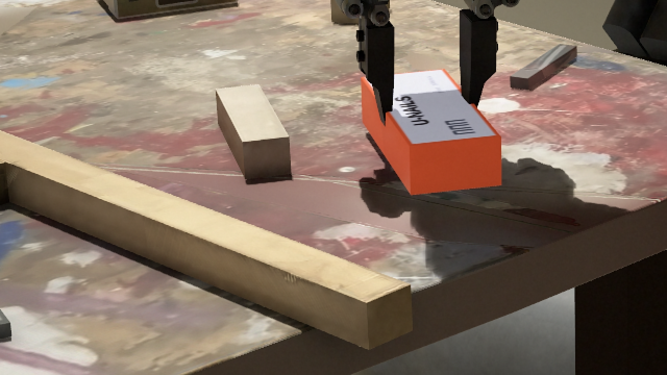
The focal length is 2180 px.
Q: Please identify which of the surface at x=650, y=47 and the tan wooden strip near x=76, y=189 is nearest the camera.
A: tan wooden strip near x=76, y=189
Q: How far is the grey rectangular bar near x=537, y=72 from where the picture was taken? Answer in inches. Digits only.
A: 44.9
Q: Checking: how far is the tan wooden strip near x=76, y=189 from the rectangular block near x=257, y=133? Answer in inches. Digits only.
A: 4.1
Q: Is the surface at x=488, y=167 less than 80 inches away from where the picture was taken? Answer yes or no.
A: yes
Q: Tell me if the rectangular block near x=257, y=133 is nearer to the camera than 20 inches. Answer yes or no.
A: no
Q: From the camera's point of view, how much farther is the surface at x=586, y=371 than the surface at x=273, y=242? Answer in inches. Digits only.
A: 10.1
